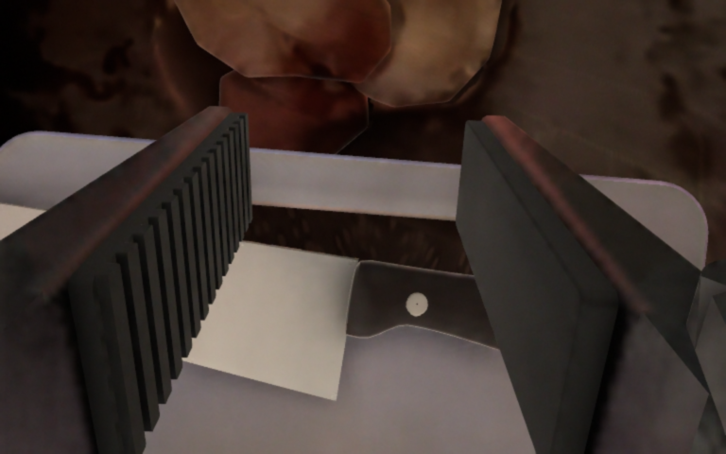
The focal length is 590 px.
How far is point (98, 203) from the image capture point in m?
0.06

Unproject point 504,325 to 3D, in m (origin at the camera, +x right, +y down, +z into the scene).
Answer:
(0.017, 0.012, 0.073)

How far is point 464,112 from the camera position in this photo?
1.082 ft

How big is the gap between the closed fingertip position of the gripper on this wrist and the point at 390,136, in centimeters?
24.4

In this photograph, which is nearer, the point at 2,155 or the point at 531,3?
the point at 2,155

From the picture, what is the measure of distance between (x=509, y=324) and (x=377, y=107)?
0.980 feet

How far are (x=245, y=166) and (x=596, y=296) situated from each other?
0.230ft

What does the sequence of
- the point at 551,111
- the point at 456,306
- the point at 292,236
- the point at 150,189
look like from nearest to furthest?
the point at 150,189 < the point at 456,306 < the point at 551,111 < the point at 292,236

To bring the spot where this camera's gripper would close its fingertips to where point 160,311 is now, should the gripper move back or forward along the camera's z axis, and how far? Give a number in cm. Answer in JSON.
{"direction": "back", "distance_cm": 4.8}

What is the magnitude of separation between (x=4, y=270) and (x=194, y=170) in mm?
31

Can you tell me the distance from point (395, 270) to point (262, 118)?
203 mm

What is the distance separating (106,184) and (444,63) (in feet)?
0.90

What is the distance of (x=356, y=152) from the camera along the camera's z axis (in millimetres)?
353

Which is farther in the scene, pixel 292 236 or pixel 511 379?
pixel 292 236

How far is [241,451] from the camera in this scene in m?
0.17

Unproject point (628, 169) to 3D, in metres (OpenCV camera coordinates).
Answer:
(0.114, -0.025, 0.253)

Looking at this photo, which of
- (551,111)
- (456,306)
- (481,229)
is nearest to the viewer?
(481,229)

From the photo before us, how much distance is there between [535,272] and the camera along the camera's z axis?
0.200 feet

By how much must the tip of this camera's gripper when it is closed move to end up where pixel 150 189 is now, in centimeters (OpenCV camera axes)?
(-2.3, 0.6, -4.3)

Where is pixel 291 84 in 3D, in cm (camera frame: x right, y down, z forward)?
(-4.1, -8.1, 33.5)

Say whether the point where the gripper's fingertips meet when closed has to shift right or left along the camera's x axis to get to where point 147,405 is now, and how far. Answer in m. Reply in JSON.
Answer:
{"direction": "left", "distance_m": 0.020}

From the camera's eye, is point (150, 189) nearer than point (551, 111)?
Yes

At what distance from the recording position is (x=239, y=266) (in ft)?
0.53

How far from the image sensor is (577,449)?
54mm

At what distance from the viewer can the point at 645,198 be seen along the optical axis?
166mm

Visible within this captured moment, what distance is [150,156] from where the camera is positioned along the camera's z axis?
0.08 meters
